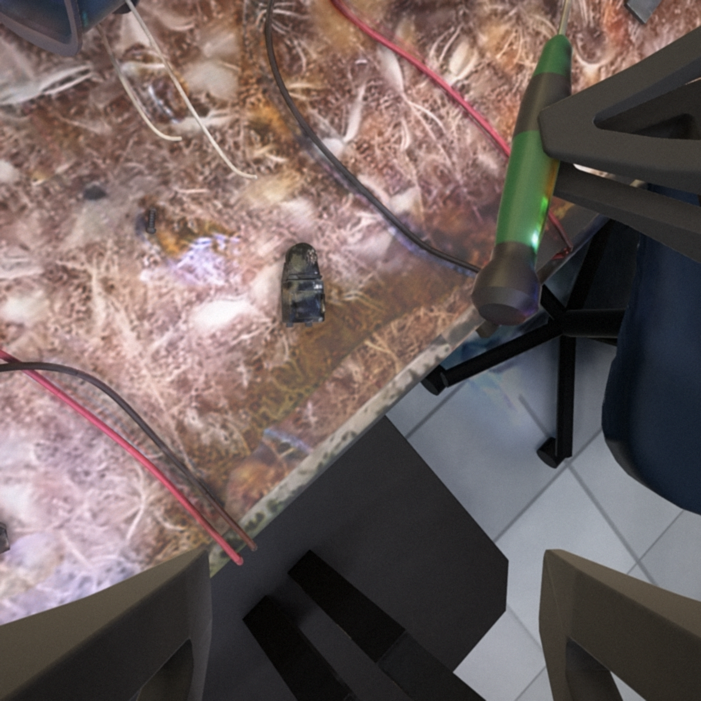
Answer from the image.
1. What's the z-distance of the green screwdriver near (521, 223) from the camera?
Maybe 22.9 cm.
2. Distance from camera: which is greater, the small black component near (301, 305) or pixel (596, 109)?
The small black component near (301, 305) is deeper.
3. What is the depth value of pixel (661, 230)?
That's 25.3 cm.
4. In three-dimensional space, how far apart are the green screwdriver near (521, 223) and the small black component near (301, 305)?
Somewhere around 19.2 cm.
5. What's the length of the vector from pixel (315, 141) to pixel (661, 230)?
I get 21.4 cm.
